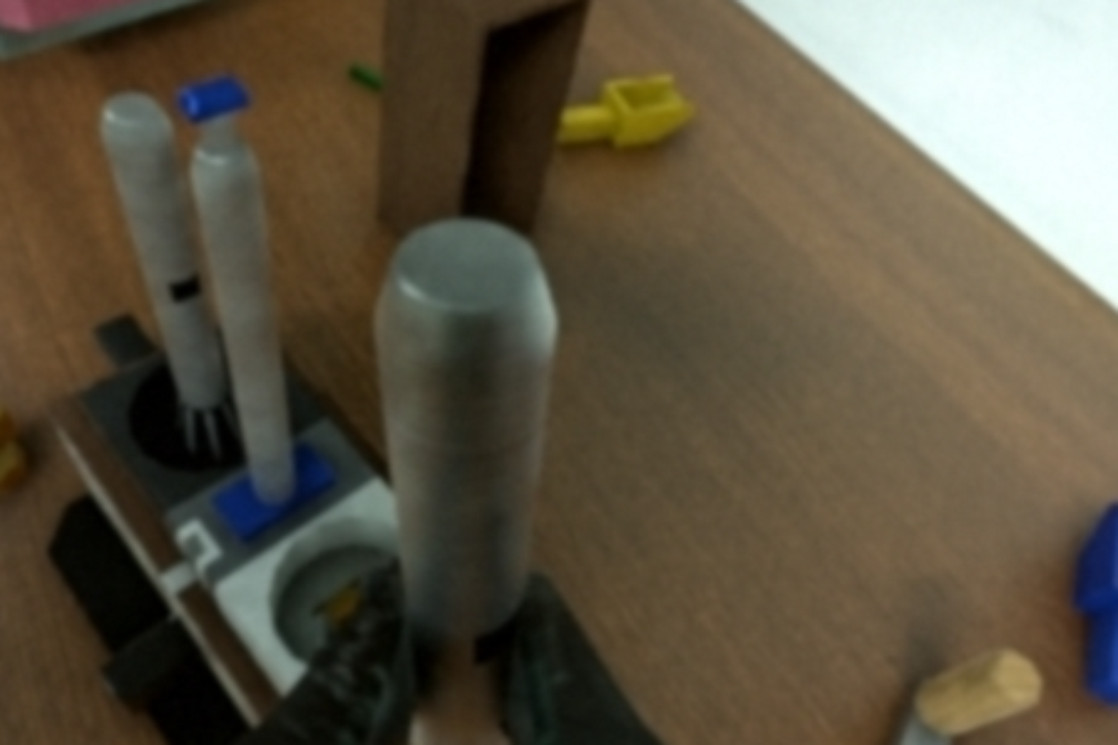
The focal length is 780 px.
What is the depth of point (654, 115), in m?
0.430
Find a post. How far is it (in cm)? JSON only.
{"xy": [247, 304], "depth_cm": 13.8}
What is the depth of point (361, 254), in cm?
35.4
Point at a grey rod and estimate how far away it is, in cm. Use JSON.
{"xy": [468, 301], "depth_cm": 4.5}
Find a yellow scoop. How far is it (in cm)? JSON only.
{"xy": [649, 103], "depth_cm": 45.5}
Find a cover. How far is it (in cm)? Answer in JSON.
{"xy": [468, 98], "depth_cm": 27.8}
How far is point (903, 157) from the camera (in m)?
0.485
